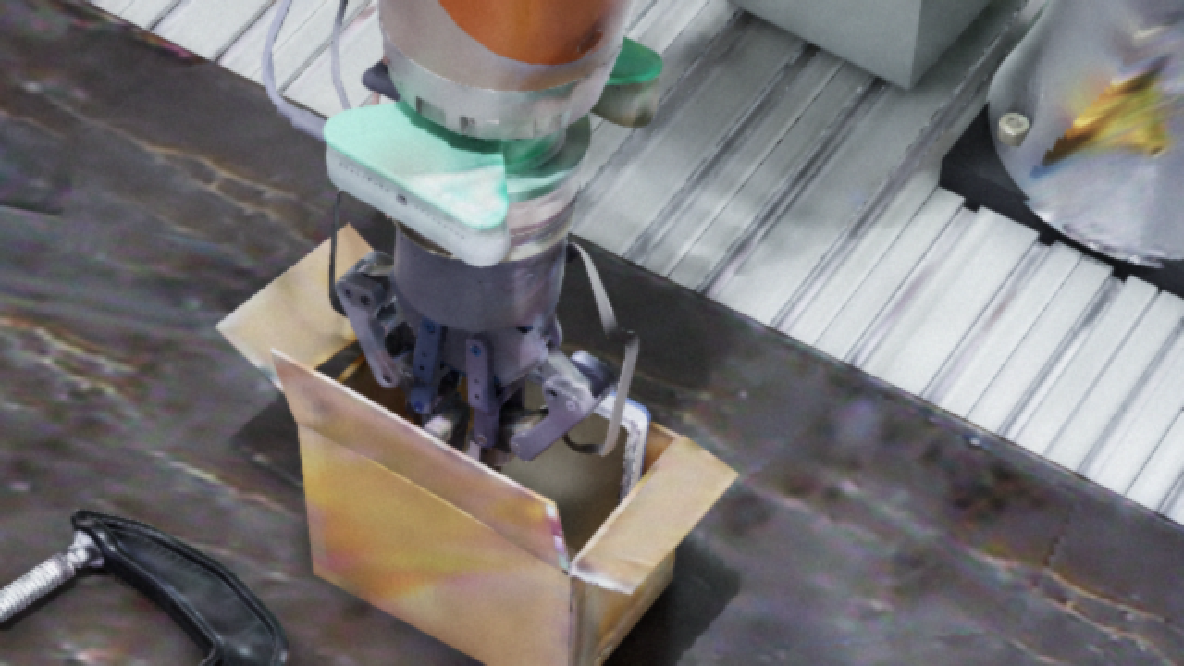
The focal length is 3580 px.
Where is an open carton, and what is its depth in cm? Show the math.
Pixel: (363, 511)
Edge pixels: (259, 371), (660, 593)
Span in pixels = √((660 - 259)² + (593 - 371)²) = 458 px
Real span ≈ 22.4 cm
Distance from the camera = focal length · real span / span in pixels = 3580 · 22.4 / 458 = 175.1 cm
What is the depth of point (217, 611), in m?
1.72
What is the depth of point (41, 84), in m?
1.97
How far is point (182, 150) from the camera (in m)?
1.94
